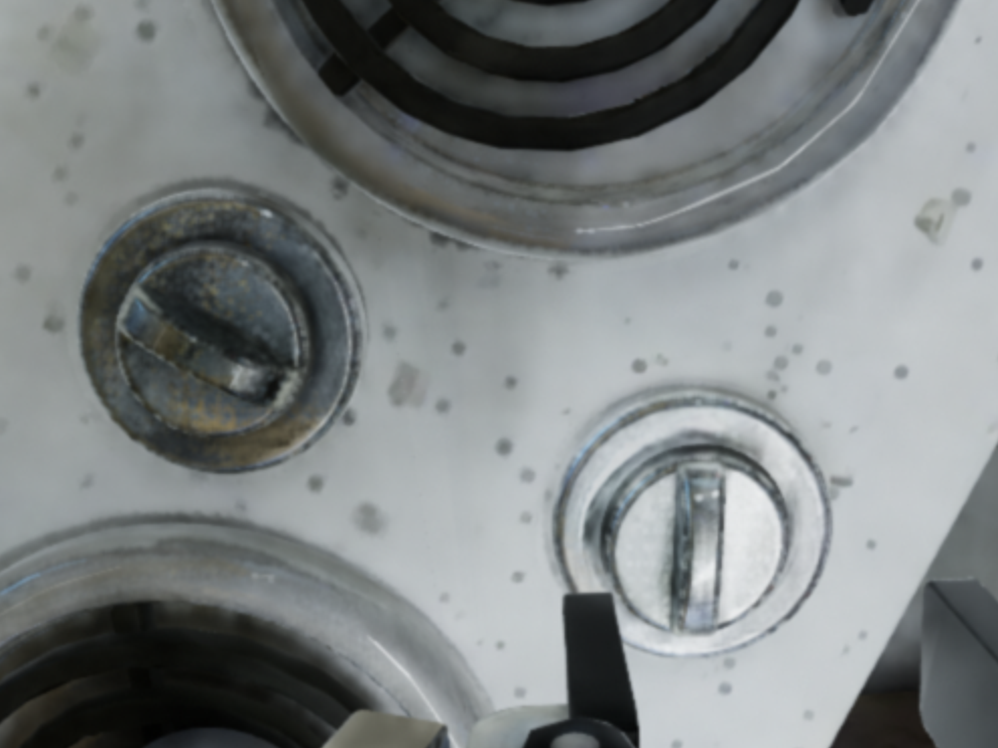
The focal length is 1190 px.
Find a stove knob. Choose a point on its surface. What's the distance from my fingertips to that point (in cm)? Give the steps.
Where the fingertips would meet: pixel (765, 635), depth ≈ 16.5 cm
Stove knob: pixel (692, 549), depth ≈ 20.9 cm
Ahead = object depth - fingertip depth = 20.9 - 16.5 = 4.4 cm
Right of the fingertips ≈ -0.3 cm
Down from the fingertips ≈ -0.6 cm
Total distance = √(ahead² + right² + down²) = √(4.4² + (-0.3)² + (-0.6)²) = 4.5 cm
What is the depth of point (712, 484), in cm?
21.0
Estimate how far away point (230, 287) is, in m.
0.21
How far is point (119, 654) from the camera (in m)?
0.22
